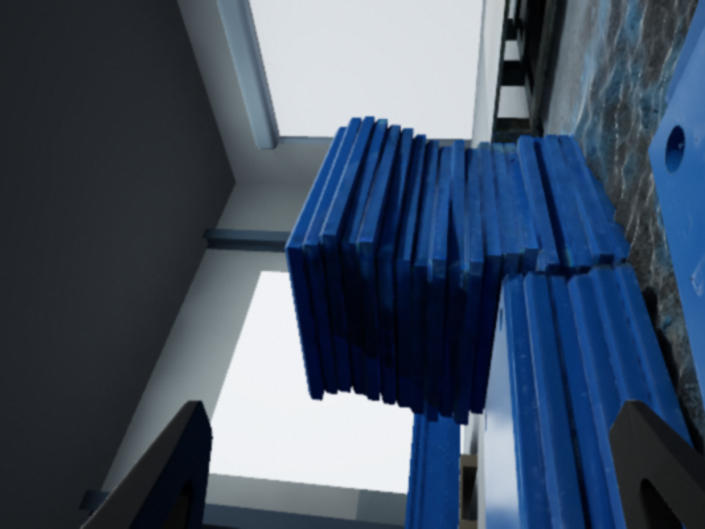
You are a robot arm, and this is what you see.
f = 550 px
**What's the length of the vector from the spot at pixel column 437, row 180 to the spot at pixel column 438, row 382? Give it in centimeters. Number only.**
41.9

**am i right that the spot at pixel column 667, row 226 is further from camera than the spot at pixel column 372, row 348**
No.

**Estimate depth: the spot at pixel column 438, row 382. Give it in centimeters. Number only.**
105.1

**Please tell me the depth of the spot at pixel column 603, row 128 as seen from the camera. Give it in centimeters. Number only.**
103.8

**depth of the spot at pixel column 544, row 262
Give it in centimeters. Number only.**
88.0

